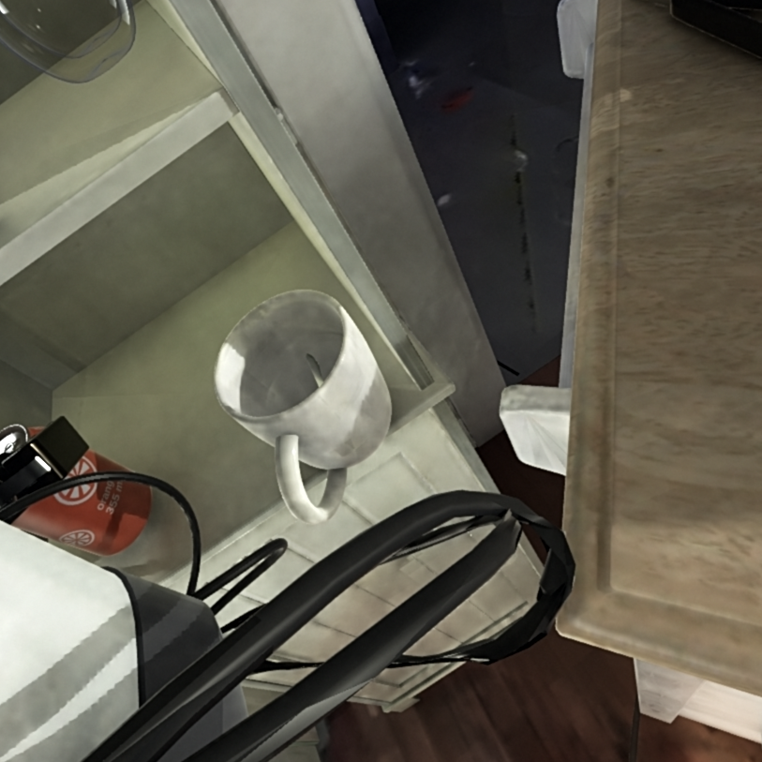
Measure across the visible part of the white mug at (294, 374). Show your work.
Real size: about 12.1 cm
Endpoints: (252, 310), (354, 465)
Size in the image = sqrt((354 - 252)^2 + (465 - 310)^2) = 186 px
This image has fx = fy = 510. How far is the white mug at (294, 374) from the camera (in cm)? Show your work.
Depth = focal length * real size / size in the image = 510 * 12.1 / 186 = 33.2 cm
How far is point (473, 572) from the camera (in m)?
0.080
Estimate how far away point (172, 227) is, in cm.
52.8
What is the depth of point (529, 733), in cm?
85.4
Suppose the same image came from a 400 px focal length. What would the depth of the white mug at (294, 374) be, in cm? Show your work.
Depth = focal length * real size / size in the image = 400 * 12.1 / 186 = 26.0 cm
